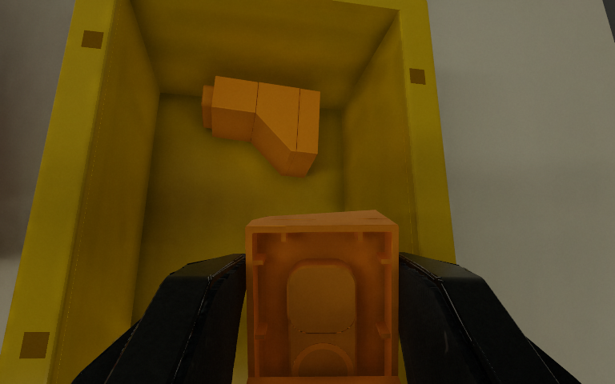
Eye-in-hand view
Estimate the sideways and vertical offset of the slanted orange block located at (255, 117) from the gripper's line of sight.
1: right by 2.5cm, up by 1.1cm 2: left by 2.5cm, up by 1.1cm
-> 2
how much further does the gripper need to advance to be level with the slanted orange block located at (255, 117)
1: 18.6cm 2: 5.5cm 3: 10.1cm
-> 3
